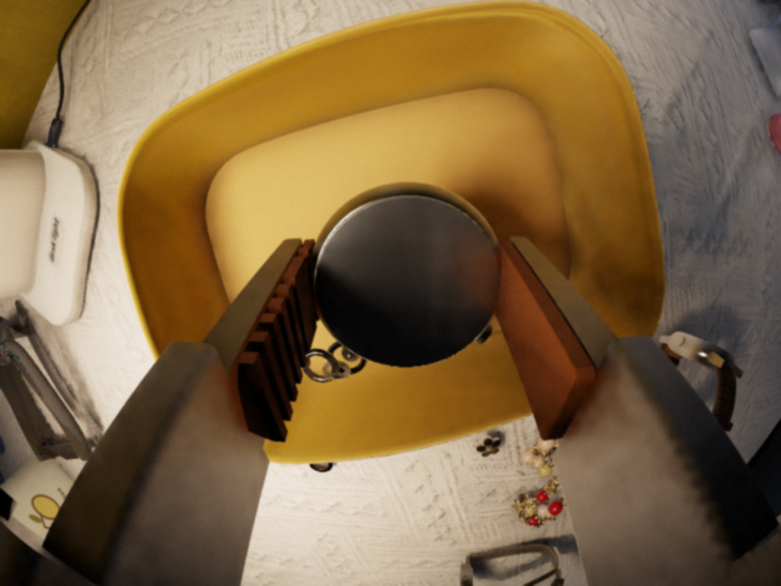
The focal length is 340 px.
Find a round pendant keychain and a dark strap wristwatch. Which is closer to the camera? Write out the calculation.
Round pendant keychain: pixel (406, 284), depth ≈ 6.4 cm
Dark strap wristwatch: pixel (556, 560), depth ≈ 15.4 cm
Comparison: 6.4 < 15.4
Closer to the camera: round pendant keychain
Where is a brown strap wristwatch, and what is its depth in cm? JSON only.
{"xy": [679, 348], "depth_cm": 11.7}
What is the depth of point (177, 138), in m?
0.086
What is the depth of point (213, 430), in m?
0.030
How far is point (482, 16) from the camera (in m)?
0.068
